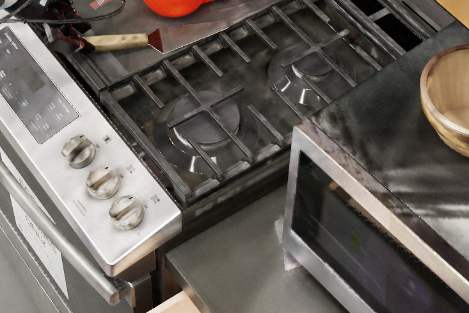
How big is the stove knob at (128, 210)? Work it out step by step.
Actual size ≈ 5.1 cm
Endpoints: (114, 225), (139, 200)
Size in pixels = √((139 - 114)² + (225 - 200)²) = 35 px
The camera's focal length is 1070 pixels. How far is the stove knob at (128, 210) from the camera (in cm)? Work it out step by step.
Distance = focal length · actual size / size in pixels = 1070 · 5.1 / 35 = 155.9 cm
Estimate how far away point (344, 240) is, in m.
1.483
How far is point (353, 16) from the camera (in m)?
1.889
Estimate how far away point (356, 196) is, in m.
1.396
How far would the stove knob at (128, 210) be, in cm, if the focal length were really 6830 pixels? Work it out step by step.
Distance = focal length · actual size / size in pixels = 6830 · 5.1 / 35 = 995.2 cm
